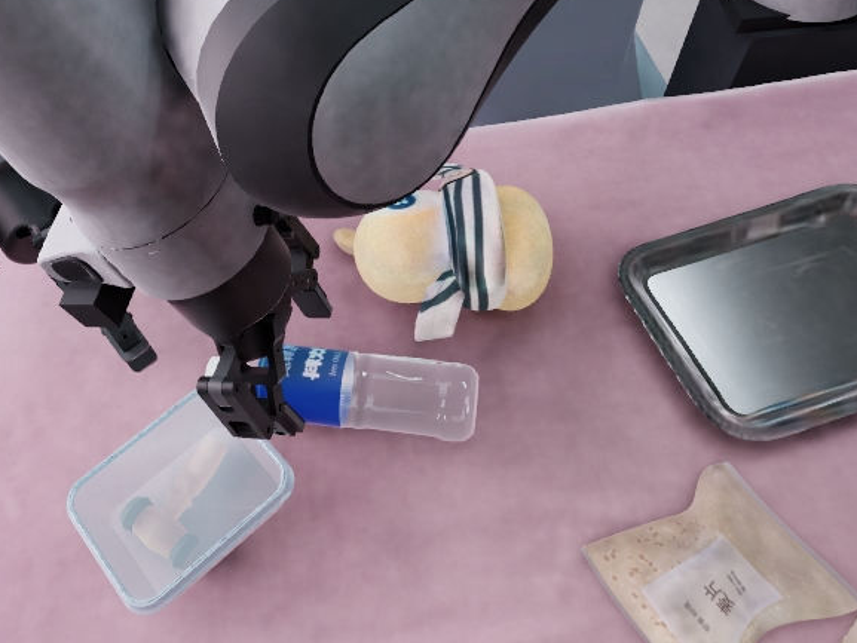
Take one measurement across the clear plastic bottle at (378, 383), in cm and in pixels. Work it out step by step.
Actual size ≈ 5.7 cm
Opposite edges: (373, 428), (382, 355)
Apparent size = √((382 − 373)² + (428 − 355)²) = 74 px
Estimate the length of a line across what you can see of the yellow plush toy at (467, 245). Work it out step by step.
Actual size ≈ 14.6 cm
Opposite edges: (384, 297), (537, 203)
Apparent size = √((537 − 384)² + (297 − 203)²) = 180 px
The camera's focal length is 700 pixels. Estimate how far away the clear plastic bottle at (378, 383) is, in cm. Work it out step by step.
Distance = focal length × actual size ÷ apparent size = 700 × 5.7 ÷ 74 = 53.9 cm
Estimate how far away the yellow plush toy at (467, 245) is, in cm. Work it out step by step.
Distance = focal length × actual size ÷ apparent size = 700 × 14.6 ÷ 180 = 56.8 cm
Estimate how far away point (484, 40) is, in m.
0.230
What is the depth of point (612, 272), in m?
0.616
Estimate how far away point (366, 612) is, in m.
0.489
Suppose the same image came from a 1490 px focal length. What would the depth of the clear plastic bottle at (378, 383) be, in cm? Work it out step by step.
Distance = focal length × actual size ÷ apparent size = 1490 × 5.7 ÷ 74 = 114.8 cm
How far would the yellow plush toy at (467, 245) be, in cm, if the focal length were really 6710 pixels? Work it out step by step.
Distance = focal length × actual size ÷ apparent size = 6710 × 14.6 ÷ 180 = 544.3 cm
